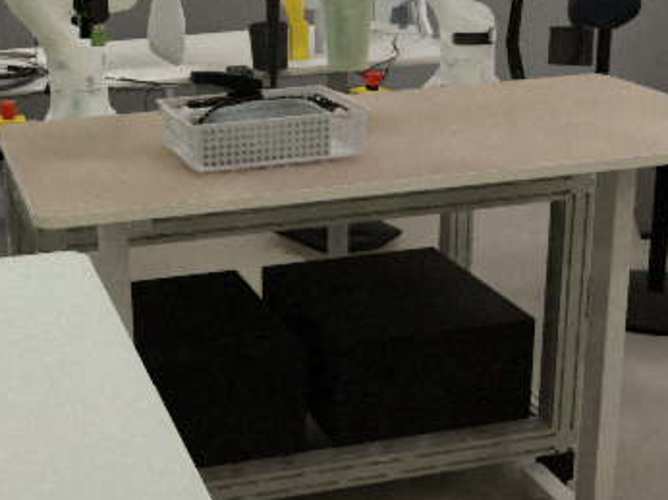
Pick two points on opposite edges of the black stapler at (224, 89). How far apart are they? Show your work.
Physical size ≈ 10.9 cm
Edge pixels: (193, 89), (260, 89)
Size in the image = 260 - 193 = 67 px
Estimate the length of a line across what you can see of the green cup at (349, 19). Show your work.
Physical size ≈ 7.6 cm
Edge pixels: (324, 19), (372, 19)
Size in the image = 372 - 324 = 48 px
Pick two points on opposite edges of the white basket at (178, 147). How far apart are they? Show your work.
Physical size ≈ 32.0 cm
Edge pixels: (164, 137), (366, 119)
Size in the image = sqrt((366 - 164)^2 + (137 - 119)^2) = 203 px
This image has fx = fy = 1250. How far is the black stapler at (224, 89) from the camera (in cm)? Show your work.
Distance from the camera = focal length * physical size / size in the image = 1250 * 10.9 / 67 = 203.4 cm
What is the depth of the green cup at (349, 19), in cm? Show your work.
Distance from the camera = focal length * physical size / size in the image = 1250 * 7.6 / 48 = 197.9 cm
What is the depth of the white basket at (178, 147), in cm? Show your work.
Distance from the camera = focal length * physical size / size in the image = 1250 * 32.0 / 203 = 197.0 cm
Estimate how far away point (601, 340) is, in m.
2.300
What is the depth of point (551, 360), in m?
2.589
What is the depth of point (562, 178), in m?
2.457
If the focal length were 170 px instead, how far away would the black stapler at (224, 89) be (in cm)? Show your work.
Distance from the camera = focal length * physical size / size in the image = 170 * 10.9 / 67 = 27.7 cm
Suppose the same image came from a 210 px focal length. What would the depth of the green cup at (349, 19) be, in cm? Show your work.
Distance from the camera = focal length * physical size / size in the image = 210 * 7.6 / 48 = 33.2 cm
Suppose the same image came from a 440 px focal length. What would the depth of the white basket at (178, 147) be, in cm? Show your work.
Distance from the camera = focal length * physical size / size in the image = 440 * 32.0 / 203 = 69.4 cm
